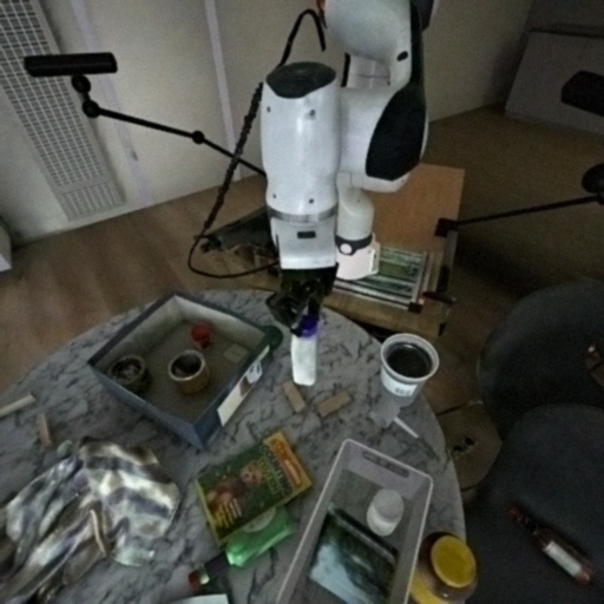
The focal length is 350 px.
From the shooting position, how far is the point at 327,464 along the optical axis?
70.0 cm

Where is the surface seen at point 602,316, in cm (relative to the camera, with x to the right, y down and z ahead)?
(92.1, 4.5, 106.2)

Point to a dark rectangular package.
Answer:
[348,545]

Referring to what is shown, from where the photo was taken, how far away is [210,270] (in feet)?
7.639

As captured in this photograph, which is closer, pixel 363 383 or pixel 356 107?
pixel 356 107

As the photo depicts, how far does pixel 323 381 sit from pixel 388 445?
20.2 cm

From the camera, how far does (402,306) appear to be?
1.039 m

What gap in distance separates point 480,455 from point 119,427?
4.492 ft

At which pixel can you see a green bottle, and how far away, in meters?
(243, 544), 0.567 meters

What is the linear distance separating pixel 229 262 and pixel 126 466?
1.853 m

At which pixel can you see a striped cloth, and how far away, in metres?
(76, 493), 0.609 metres

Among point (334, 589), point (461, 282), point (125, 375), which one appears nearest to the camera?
point (334, 589)

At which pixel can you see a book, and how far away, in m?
(220, 491), 0.663 m

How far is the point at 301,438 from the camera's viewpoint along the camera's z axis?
739 millimetres

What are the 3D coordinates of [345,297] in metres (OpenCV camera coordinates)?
(0.135, -0.013, 1.087)

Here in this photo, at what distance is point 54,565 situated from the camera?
22.22 inches

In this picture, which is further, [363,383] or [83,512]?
[363,383]

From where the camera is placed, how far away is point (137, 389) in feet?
2.616

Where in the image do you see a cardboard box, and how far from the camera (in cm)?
(172,408), 79.1 cm

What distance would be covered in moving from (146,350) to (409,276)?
2.628ft

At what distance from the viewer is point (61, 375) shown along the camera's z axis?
86.4cm

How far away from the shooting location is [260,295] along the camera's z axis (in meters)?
1.059
